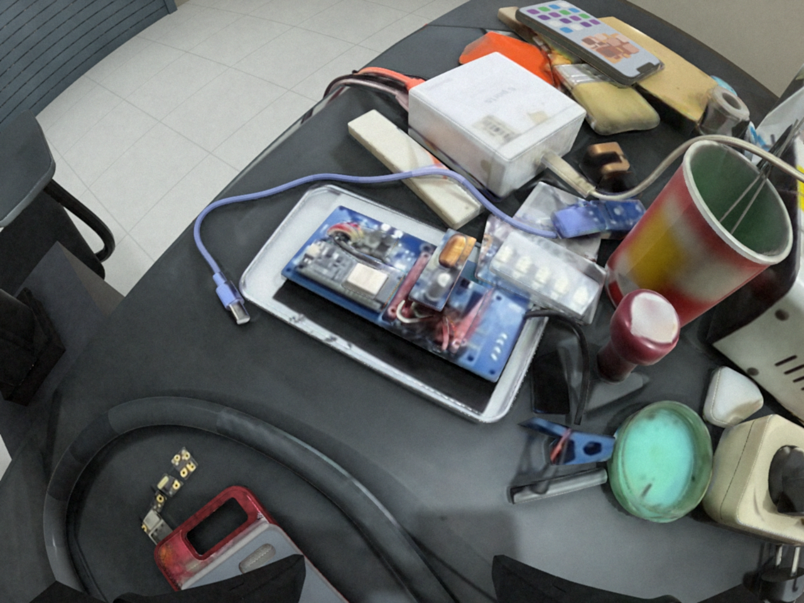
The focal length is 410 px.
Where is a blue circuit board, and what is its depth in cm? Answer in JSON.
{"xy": [401, 273], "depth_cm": 22.4}
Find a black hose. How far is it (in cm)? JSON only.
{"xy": [65, 480], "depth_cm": 16.8}
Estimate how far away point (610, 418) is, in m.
0.204
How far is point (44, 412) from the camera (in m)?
0.200
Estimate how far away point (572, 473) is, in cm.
19.3
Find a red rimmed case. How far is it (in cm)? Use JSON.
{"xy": [181, 566], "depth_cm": 16.4}
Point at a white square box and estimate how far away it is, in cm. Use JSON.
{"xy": [485, 146], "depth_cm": 22.8}
